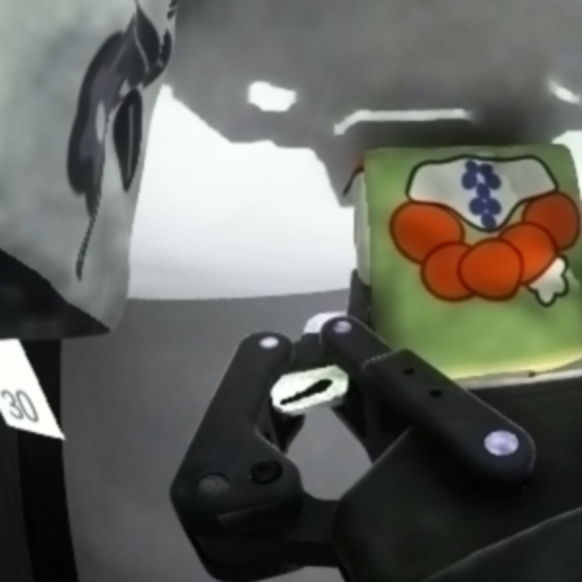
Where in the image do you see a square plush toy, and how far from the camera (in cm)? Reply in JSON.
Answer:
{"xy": [435, 257], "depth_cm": 14.0}

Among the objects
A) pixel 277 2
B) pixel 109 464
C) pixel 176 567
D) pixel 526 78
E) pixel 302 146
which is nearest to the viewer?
pixel 277 2

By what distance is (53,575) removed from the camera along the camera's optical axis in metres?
0.940

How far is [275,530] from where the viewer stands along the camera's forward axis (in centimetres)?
7.7

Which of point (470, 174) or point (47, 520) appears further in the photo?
point (47, 520)

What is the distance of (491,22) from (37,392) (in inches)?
6.01

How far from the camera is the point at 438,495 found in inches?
2.85

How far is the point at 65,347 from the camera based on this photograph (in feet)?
3.294

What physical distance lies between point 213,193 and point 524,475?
0.201 meters

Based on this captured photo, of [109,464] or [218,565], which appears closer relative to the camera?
[218,565]

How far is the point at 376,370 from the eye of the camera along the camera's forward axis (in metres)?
0.095

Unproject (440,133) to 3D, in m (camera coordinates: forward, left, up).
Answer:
(0.166, -0.056, 0.060)

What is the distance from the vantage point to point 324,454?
838 millimetres

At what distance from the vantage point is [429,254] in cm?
14.0

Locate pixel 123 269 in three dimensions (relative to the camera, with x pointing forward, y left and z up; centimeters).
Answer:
(8.8, 3.3, 0.3)

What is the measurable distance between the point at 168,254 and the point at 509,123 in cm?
27.7

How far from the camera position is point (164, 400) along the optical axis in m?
0.927

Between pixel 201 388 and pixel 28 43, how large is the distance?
917mm
